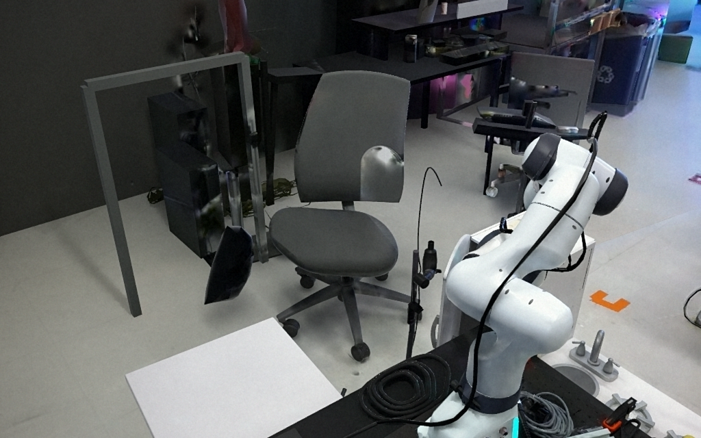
Relative to the camera, point (343,267) sits at a depth of 2.4 metres.
In camera coordinates, point (566,166) has a depth of 1.2 metres.
Going straight from point (566,166) to point (502,291) covers 0.3 metres.
Of the grey chair at (345,158) and the gray coiled cable at (558,415), the one with the larger depth is the grey chair.
Measured from the camera, point (247,374) is 1.6 metres away.
